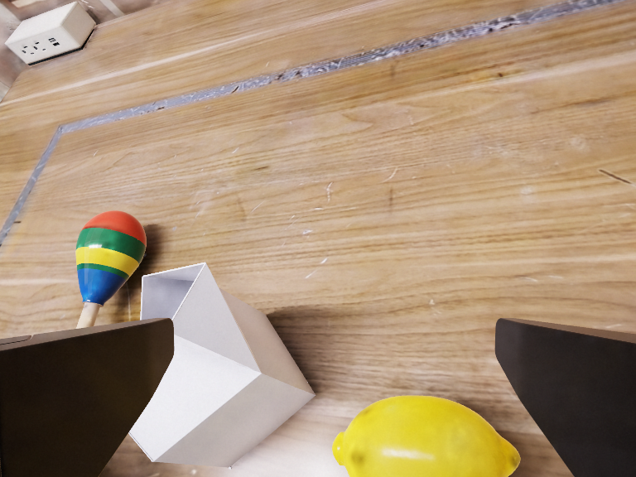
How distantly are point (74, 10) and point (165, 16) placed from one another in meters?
0.17

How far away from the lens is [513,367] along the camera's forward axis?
93 millimetres

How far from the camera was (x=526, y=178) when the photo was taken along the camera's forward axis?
11.78 inches

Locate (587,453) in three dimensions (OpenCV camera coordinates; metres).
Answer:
(0.049, 0.039, 0.070)

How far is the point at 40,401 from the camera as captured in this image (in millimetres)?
64

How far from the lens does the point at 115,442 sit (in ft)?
0.27

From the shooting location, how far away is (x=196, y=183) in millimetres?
432

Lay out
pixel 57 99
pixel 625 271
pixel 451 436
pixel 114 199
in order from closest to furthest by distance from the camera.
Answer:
pixel 451 436 → pixel 625 271 → pixel 114 199 → pixel 57 99

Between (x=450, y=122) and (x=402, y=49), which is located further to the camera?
(x=402, y=49)

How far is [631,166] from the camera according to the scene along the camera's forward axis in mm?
275

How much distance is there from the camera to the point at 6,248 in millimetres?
499

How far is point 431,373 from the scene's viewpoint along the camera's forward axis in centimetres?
25.8

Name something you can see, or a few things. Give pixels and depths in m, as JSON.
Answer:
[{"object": "multicoloured maraca", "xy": [118, 252], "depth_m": 0.361}, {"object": "white power outlet box", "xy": [65, 39], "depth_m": 0.696}]

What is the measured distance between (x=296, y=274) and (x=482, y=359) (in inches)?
6.09

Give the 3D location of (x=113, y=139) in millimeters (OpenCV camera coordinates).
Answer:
(-269, -131, 534)

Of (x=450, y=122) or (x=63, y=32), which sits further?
(x=63, y=32)

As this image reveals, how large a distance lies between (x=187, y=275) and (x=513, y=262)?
21.5cm

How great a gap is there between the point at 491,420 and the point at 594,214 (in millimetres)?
156
